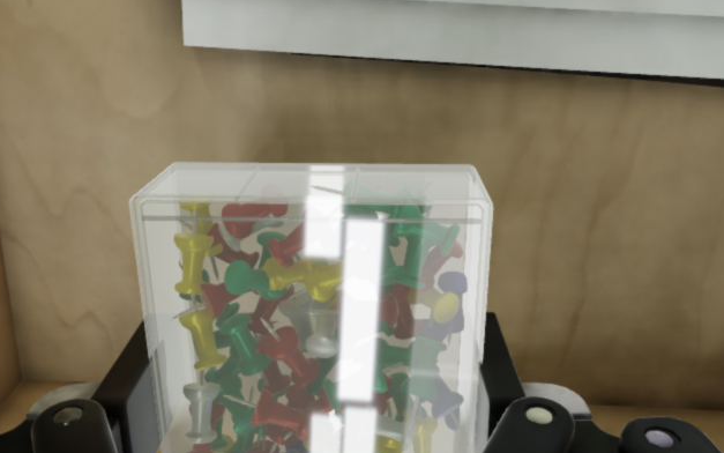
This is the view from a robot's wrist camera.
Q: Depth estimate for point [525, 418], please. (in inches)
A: around 4.4 in
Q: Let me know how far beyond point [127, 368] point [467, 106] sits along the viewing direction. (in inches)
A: around 3.4 in
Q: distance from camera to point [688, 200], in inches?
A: around 9.1 in
